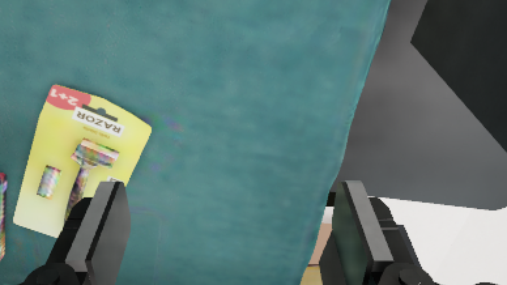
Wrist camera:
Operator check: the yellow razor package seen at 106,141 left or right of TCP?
Left
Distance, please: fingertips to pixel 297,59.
Approximately 24.6 centimetres
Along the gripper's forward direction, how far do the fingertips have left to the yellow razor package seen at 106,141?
Approximately 23.7 centimetres
